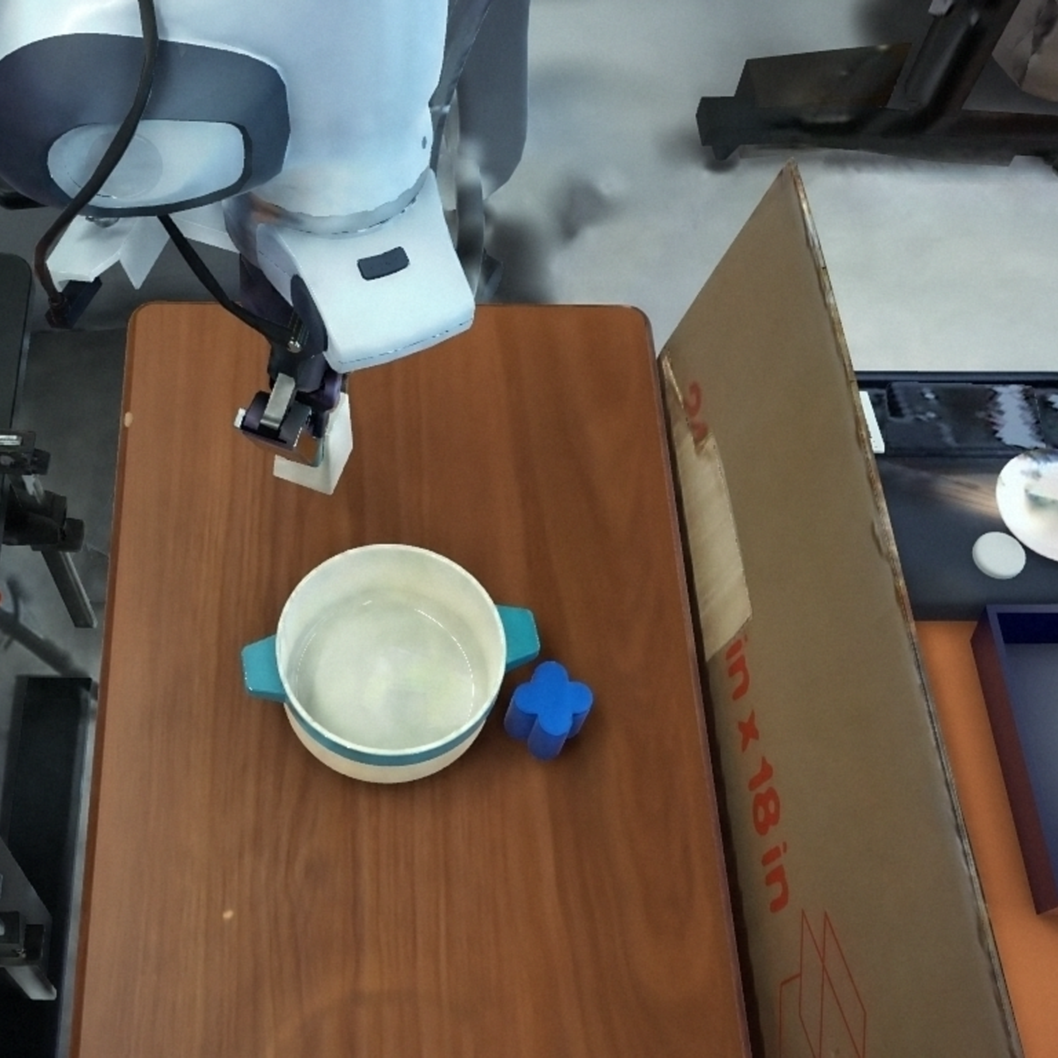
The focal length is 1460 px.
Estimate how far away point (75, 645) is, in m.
1.66
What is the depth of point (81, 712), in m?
1.57
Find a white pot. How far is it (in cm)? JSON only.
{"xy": [372, 641], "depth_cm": 84.8}
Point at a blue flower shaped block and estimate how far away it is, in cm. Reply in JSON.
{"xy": [553, 708], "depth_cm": 79.1}
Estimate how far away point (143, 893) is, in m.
0.78
